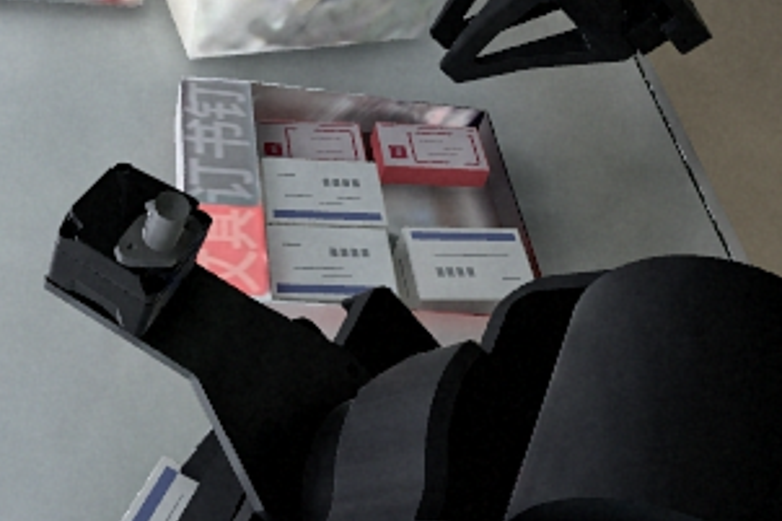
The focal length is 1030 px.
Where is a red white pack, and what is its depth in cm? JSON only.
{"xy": [394, 162], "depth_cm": 49.4}
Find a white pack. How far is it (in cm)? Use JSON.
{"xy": [301, 198], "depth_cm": 45.0}
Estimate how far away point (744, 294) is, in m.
0.19
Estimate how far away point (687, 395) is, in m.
0.17
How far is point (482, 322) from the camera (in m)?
0.43
